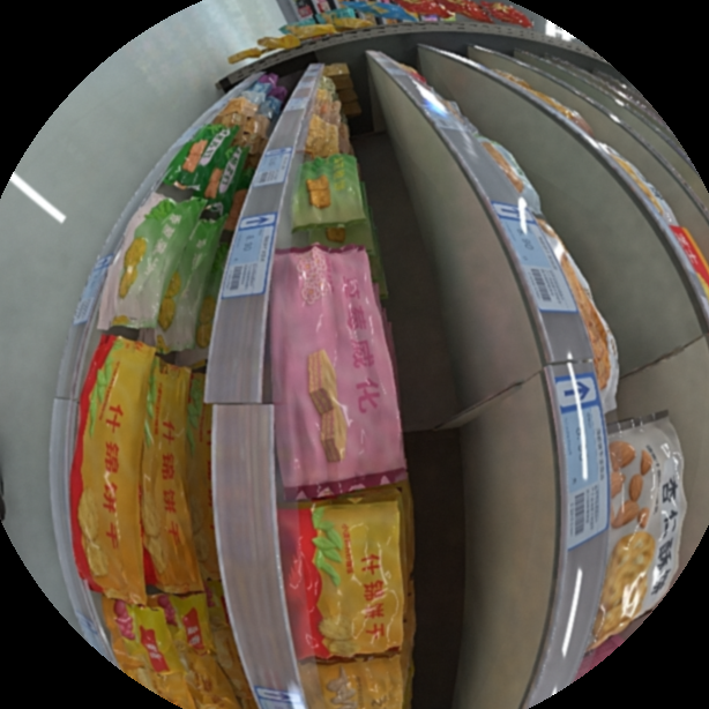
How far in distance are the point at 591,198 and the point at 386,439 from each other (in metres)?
0.373

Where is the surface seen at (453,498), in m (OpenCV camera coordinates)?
(0.187, 0.272, 0.435)

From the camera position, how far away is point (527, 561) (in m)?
0.119

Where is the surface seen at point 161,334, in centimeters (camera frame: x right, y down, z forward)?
(-24.5, -2.7, 28.0)

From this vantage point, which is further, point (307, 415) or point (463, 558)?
point (463, 558)

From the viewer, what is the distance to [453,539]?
40.5cm

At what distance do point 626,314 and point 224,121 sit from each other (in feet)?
2.539

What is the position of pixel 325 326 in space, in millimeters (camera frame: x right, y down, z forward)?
(-21, -20, 190)

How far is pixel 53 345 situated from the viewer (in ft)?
0.736

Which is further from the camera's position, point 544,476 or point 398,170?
point 398,170

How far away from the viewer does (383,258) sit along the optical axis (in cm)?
65.0

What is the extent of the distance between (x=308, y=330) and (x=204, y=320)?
0.818 feet

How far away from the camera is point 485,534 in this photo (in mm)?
249

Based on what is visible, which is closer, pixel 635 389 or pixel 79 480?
pixel 79 480

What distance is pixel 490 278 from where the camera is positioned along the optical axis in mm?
194

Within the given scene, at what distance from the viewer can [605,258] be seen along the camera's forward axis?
211 millimetres

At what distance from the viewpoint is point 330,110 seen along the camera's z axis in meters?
0.386

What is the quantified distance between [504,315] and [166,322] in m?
0.363

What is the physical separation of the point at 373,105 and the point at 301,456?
1242 millimetres

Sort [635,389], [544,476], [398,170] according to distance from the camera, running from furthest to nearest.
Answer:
[398,170], [635,389], [544,476]

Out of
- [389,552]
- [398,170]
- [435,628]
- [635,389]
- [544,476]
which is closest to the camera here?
[544,476]

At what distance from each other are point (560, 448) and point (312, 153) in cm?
45.0

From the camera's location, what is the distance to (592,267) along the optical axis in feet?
0.797
